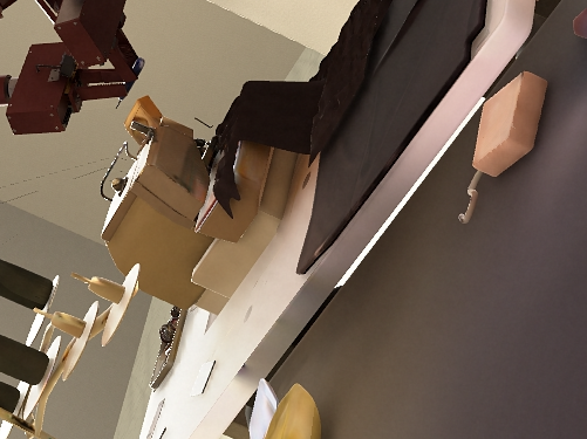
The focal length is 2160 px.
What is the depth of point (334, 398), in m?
2.51
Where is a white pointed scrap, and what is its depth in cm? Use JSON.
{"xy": [264, 396], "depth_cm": 262.7}
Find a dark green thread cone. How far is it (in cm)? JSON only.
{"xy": [1, 285], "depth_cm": 330.3}
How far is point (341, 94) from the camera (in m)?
2.91
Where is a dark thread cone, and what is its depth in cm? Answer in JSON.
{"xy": [12, 358], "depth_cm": 309.4}
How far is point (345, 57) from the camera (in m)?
3.00
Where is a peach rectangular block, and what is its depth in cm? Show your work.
Position in the image: (502, 130)
Endpoints: (497, 175), (520, 73)
Size in the image = √((520 − 497)² + (175 − 73)²) = 105 px
Real size ≈ 10.8 cm
Distance from the camera = focal length × real size / size in the image = 2160 × 10.8 / 105 = 222.2 cm
